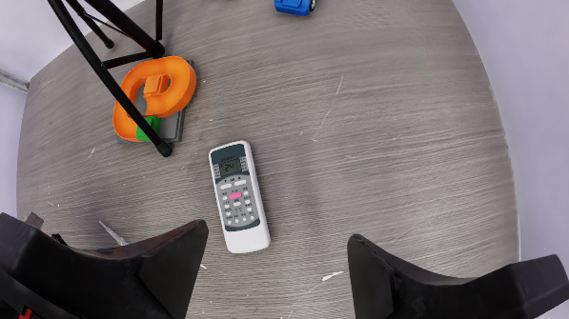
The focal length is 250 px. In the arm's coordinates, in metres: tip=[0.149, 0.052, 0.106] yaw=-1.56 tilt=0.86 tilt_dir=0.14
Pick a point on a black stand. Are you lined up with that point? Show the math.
Black stand: at (108, 6)
Where the gripper would land if lowered vertically: (302, 211)
Offset right in the image ~ -0.236 m
Offset up in the image ~ 0.225 m
Image right, in the arm's axes = (cos(yaw), sin(yaw)) = (cos(-1.56), sin(-1.56)) = (0.011, -1.000)
Image up, in the arm's axes = (-sin(yaw), cos(yaw)) = (1.000, 0.011)
Move = offset right * image right + offset up * image up = -0.236 * (0.011, -1.000) + 0.225 * (1.000, 0.011) = (0.222, 0.238) m
Target = tip + move = (0.149, 0.052) + (0.222, 0.238) = (0.371, 0.290) m
Length of the move = sqrt(0.222**2 + 0.238**2) = 0.325 m
Lined up (within 0.02 m)? 0.325 >= 0.02, so no
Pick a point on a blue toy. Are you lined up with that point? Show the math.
Blue toy: at (298, 3)
Where the gripper would land if lowered vertically: (302, 211)
Offset right in the image ~ -0.018 m
Offset up in the image ~ 0.289 m
Image right, in the arm's axes = (cos(yaw), sin(yaw)) = (cos(-1.56), sin(-1.56)) = (0.011, -1.000)
Image up, in the arm's axes = (-sin(yaw), cos(yaw)) = (1.000, 0.011)
Move = offset right * image right + offset up * image up = -0.018 * (0.011, -1.000) + 0.289 * (1.000, 0.011) = (0.289, 0.021) m
Target = tip + move = (0.149, 0.052) + (0.289, 0.021) = (0.438, 0.073) m
Length of the move = sqrt(0.289**2 + 0.021**2) = 0.290 m
Lined up (within 0.02 m)? 0.290 >= 0.02, so no
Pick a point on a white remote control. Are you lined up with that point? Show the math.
White remote control: at (246, 218)
Where the gripper would land if lowered vertically: (302, 211)
Offset right in the image ~ -0.064 m
Offset up in the image ~ -0.011 m
Image right, in the arm's axes = (cos(yaw), sin(yaw)) = (cos(-1.56), sin(-1.56)) = (0.011, -1.000)
Image up, in the arm's axes = (-sin(yaw), cos(yaw)) = (1.000, 0.011)
Move = offset right * image right + offset up * image up = -0.064 * (0.011, -1.000) + (-0.011) * (1.000, 0.011) = (-0.012, 0.064) m
Target = tip + move = (0.149, 0.052) + (-0.012, 0.064) = (0.137, 0.116) m
Length of the move = sqrt((-0.012)**2 + 0.064**2) = 0.065 m
Lined up (within 0.02 m)? 0.065 >= 0.02, so no
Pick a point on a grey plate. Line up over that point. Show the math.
Grey plate: at (170, 134)
Where the gripper would land if lowered vertically: (302, 211)
Offset right in the image ~ -0.187 m
Offset up in the image ~ 0.089 m
Image right, in the arm's axes = (cos(yaw), sin(yaw)) = (cos(-1.56), sin(-1.56)) = (0.011, -1.000)
Image up, in the arm's axes = (-sin(yaw), cos(yaw)) = (1.000, 0.011)
Move = offset right * image right + offset up * image up = -0.187 * (0.011, -1.000) + 0.089 * (1.000, 0.011) = (0.087, 0.188) m
Target = tip + move = (0.149, 0.052) + (0.087, 0.188) = (0.236, 0.240) m
Length of the move = sqrt(0.087**2 + 0.188**2) = 0.207 m
Lined up to begin with (within 0.02 m)? 0.207 >= 0.02, so no
